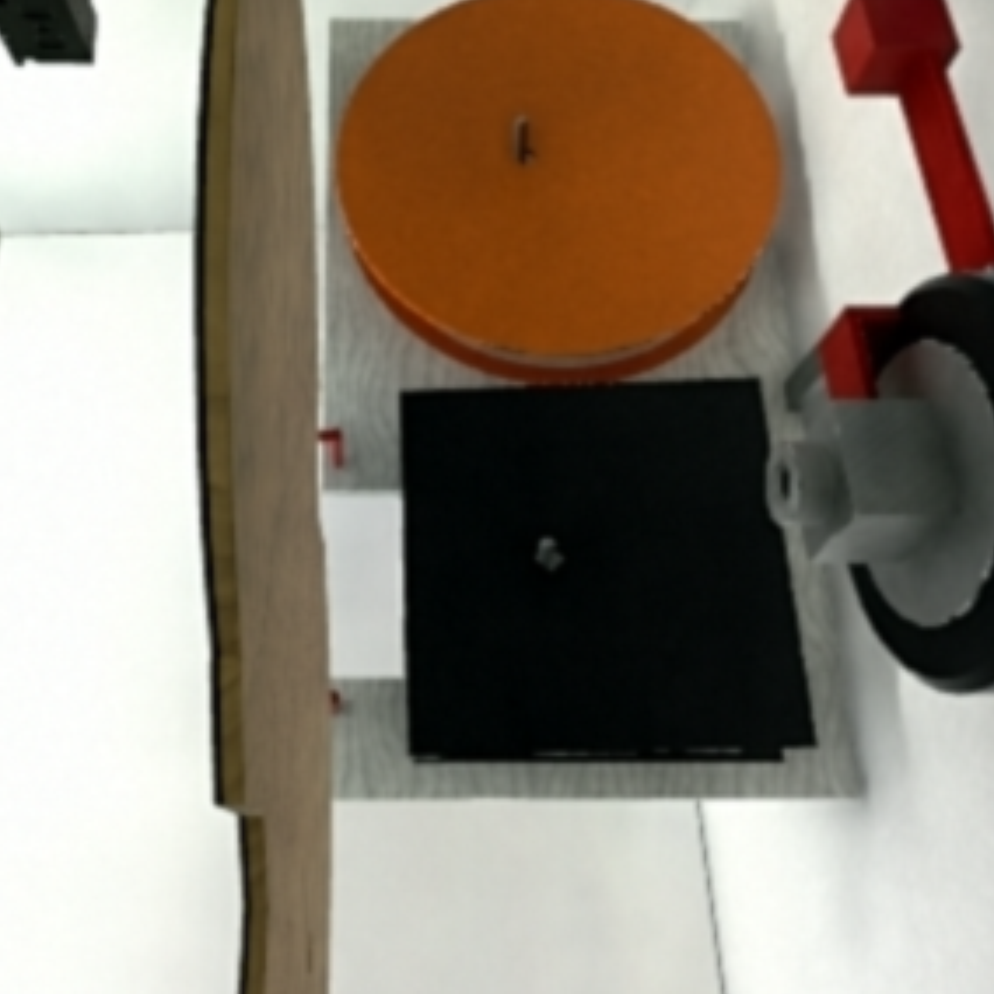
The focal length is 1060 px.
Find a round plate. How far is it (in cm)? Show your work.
Pixel: (596, 85)
Edges: (336, 169), (779, 169)
Size in the image = 779 - 336 = 443 px
Actual size ≈ 18.7 cm
Distance from the camera = focal length × actual size / size in the image = 1060 × 18.7 / 443 = 44.7 cm
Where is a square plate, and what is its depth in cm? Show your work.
Pixel: (708, 572)
Edges: (402, 576), (790, 561)
Size in the image = √((790 - 402)² + (576 - 561)²) = 388 px
Actual size ≈ 14.1 cm
Distance from the camera = focal length × actual size / size in the image = 1060 × 14.1 / 388 = 38.5 cm
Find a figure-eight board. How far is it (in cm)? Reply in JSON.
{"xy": [236, 127], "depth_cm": 9.4}
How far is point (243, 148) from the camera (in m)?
0.099
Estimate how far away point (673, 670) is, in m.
0.372
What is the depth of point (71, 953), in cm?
56.6
